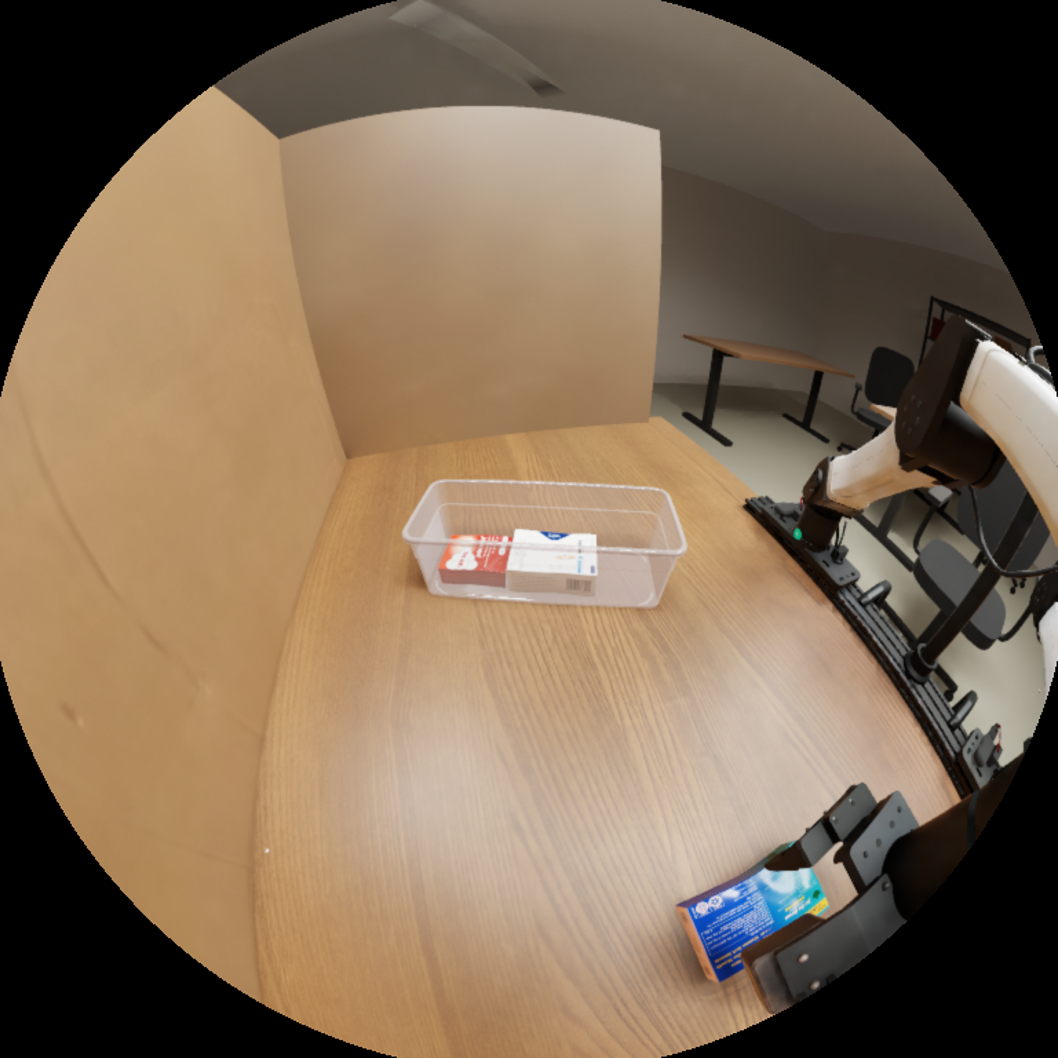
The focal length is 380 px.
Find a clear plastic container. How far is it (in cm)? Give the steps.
Position in the image: (613, 566)
Endpoints: (402, 535), (685, 550)
Apparent size = √((685 - 402)² + (550 - 535)²) = 283 px
Physical size ≈ 32.3 cm
Distance = focal length × physical size / apparent size = 380 × 32.3 / 283 = 43.4 cm
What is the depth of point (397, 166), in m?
0.453
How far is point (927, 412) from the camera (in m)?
0.146
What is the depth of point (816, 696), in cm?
30.9
